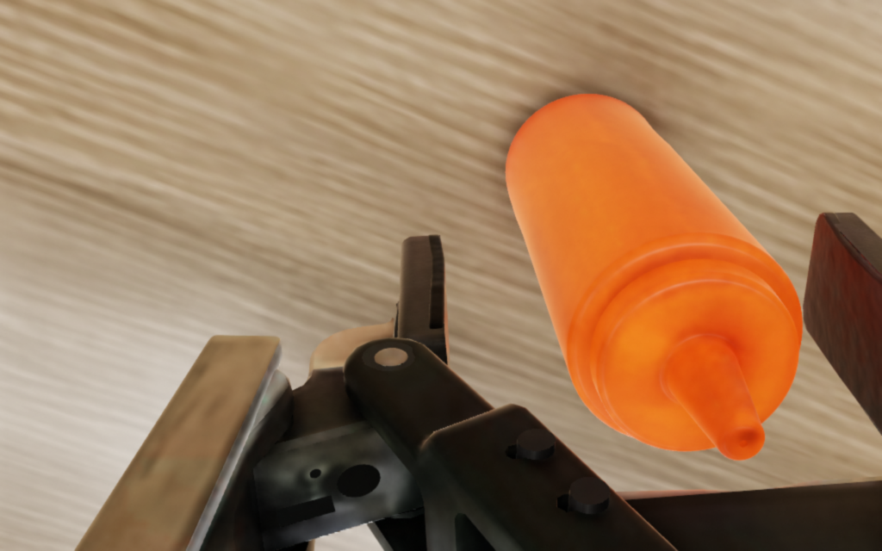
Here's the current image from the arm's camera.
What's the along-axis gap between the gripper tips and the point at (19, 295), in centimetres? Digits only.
5.2
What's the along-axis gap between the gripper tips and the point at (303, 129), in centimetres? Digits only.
5.1
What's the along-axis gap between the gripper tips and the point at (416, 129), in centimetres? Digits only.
5.1
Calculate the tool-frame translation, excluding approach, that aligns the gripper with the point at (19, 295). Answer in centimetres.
left: 13.4 and down: 3.4
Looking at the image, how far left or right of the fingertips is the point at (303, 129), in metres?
left: 0.062
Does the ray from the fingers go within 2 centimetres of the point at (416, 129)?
no
